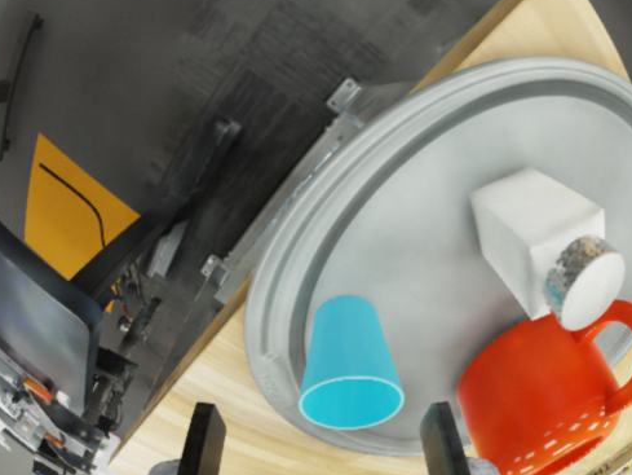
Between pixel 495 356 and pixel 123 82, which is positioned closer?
pixel 495 356

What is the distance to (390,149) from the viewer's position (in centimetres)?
10.4

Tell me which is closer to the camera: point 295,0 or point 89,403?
point 89,403

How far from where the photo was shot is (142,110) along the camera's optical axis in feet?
2.541

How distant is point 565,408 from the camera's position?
0.306 feet

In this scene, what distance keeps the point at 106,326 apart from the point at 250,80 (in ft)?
4.371

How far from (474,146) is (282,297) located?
0.107 meters

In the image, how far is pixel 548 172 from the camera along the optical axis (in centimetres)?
11.0

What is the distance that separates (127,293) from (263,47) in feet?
3.567

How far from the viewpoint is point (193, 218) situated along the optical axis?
0.941 m

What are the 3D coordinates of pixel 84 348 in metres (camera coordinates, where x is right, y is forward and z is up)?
(-0.181, 0.175, -0.085)

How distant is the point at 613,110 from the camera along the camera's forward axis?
90 mm

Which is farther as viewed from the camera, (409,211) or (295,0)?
(295,0)

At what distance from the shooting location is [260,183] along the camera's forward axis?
88.4 cm

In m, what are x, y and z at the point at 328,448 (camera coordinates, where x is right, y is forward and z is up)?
(0.012, 0.234, -0.197)

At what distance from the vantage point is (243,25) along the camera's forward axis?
0.669m

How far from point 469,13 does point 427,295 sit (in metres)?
0.909
